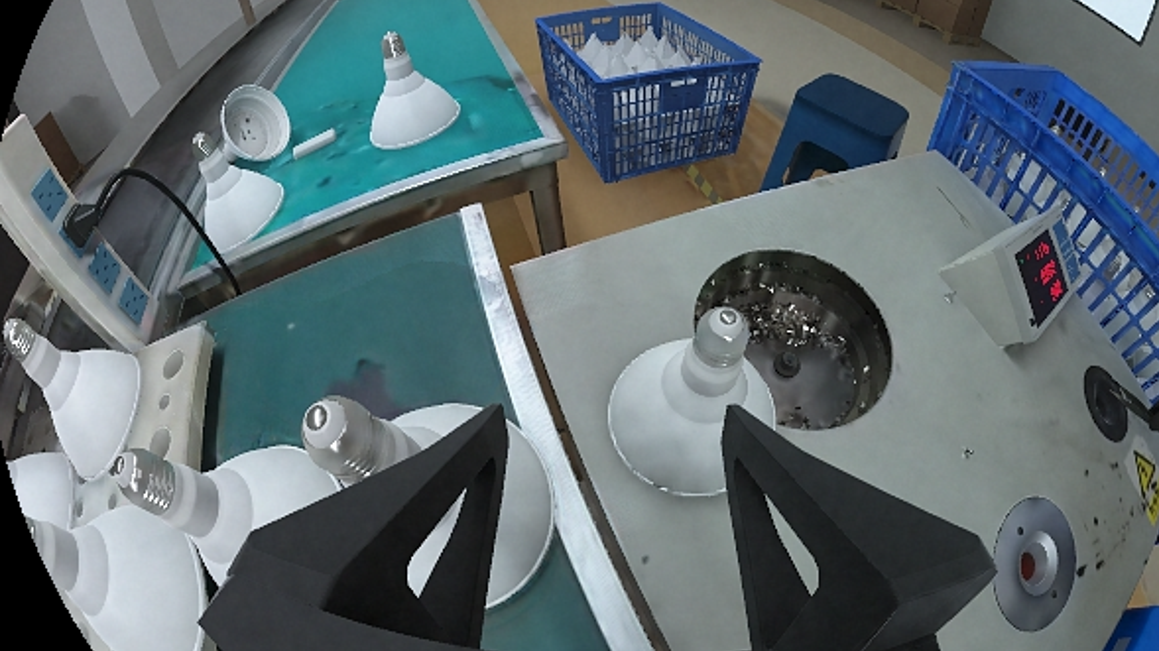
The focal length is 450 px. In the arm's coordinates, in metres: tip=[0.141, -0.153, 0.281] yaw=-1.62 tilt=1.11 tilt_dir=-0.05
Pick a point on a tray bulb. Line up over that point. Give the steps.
Tray bulb: pixel (130, 362)
Spot straight below the gripper: (621, 523)
Gap right in the picture ~ -0.396 m
Gap up in the picture ~ 0.036 m
Picture right, in the arm's axes = (cos(yaw), sin(yaw)) = (cos(-1.62), sin(-1.62)) = (-0.049, -0.999)
Picture up, in the arm's axes = (-sin(yaw), cos(yaw)) = (0.999, -0.049)
Move = gap right * picture right + gap up * picture up = -0.396 * (-0.049, -0.999) + 0.036 * (0.999, -0.049) = (0.055, 0.394) m
Goal = tip + move = (0.141, -0.153) + (0.055, 0.394) = (0.196, 0.241) m
Distance to move = sqrt(0.055**2 + 0.394**2) = 0.398 m
Lined up before moving (within 0.02 m)? 0.398 >= 0.02, so no
